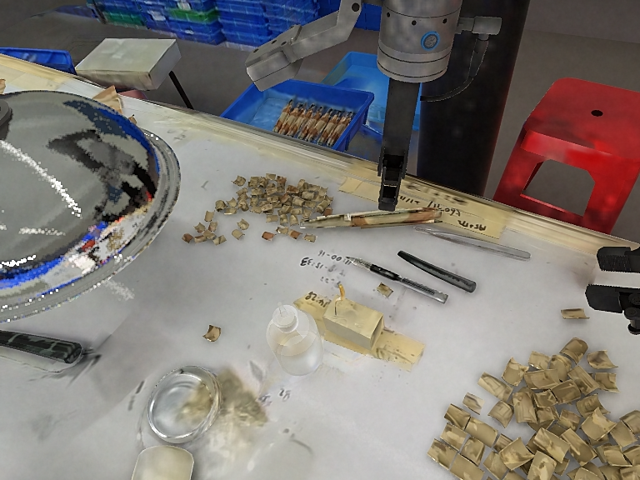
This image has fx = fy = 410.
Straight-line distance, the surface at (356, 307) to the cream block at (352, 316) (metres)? 0.011
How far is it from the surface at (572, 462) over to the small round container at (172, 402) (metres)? 0.354
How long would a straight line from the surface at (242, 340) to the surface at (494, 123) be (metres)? 0.494
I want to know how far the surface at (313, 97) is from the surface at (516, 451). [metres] 1.058
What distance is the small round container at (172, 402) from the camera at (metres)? 0.404
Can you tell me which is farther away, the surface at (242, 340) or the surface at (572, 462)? surface at (242, 340)
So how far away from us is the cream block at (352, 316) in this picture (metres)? 0.405
